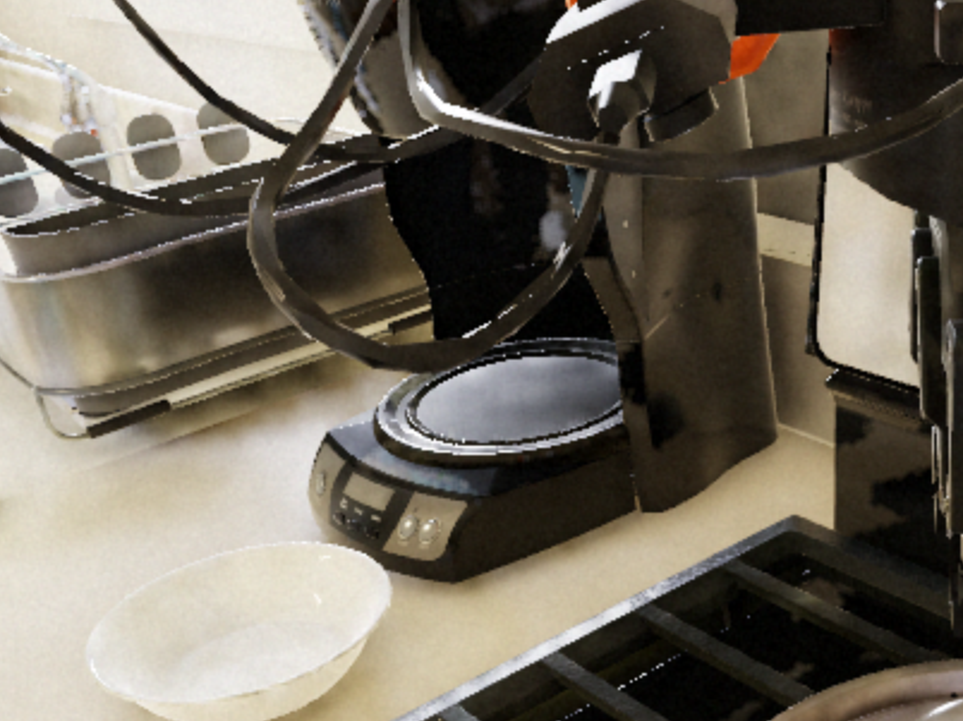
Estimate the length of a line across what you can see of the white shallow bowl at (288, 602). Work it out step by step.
Real span: about 13.1 cm
Opposite edges: (91, 675), (390, 600)
Apparent span = sqrt((390 - 91)^2 + (675 - 600)^2) = 308 px
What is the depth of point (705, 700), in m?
0.646
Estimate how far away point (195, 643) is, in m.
0.716
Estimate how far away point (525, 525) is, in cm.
75.8
